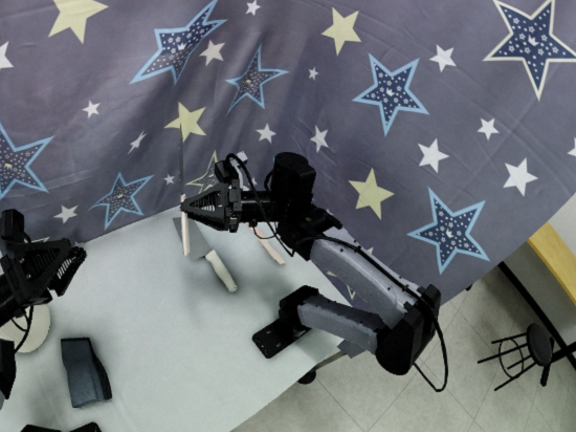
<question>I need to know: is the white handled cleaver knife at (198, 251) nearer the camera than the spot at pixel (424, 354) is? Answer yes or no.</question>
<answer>yes</answer>
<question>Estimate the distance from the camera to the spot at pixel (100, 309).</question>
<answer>about 554mm</answer>
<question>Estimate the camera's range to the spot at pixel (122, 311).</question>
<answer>about 572mm</answer>
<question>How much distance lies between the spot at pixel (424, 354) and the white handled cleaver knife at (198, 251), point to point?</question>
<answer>about 1554mm</answer>
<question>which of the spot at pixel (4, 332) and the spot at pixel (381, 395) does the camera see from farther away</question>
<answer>the spot at pixel (381, 395)</answer>
